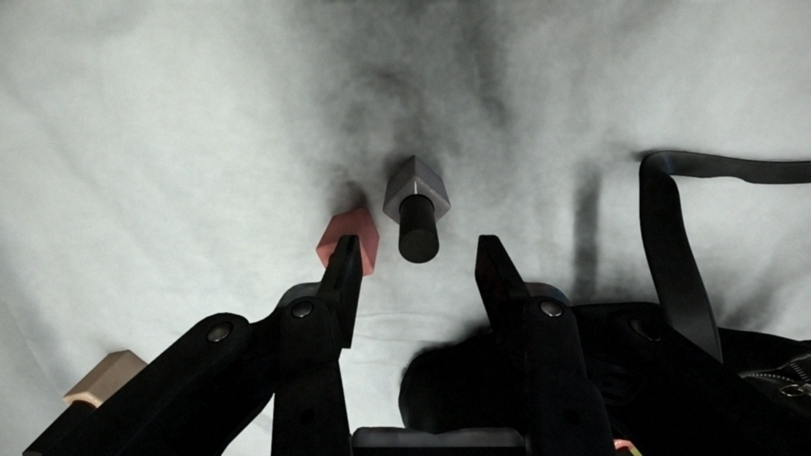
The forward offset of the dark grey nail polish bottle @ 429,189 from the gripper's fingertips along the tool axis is 35 millimetres.
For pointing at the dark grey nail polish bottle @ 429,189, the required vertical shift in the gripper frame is up.
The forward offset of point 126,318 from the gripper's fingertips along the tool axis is 80 millimetres.
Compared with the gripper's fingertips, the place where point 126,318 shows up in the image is lower.
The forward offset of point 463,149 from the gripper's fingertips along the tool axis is 78 millimetres.
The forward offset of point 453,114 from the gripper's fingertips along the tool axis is 78 millimetres.
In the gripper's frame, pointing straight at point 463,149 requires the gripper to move up.
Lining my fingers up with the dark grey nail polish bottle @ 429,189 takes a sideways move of 7 millimetres right.
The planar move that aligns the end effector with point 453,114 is 23 millimetres right and 43 millimetres up.
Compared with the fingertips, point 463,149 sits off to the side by 30 millimetres right.
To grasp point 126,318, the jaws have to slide left.
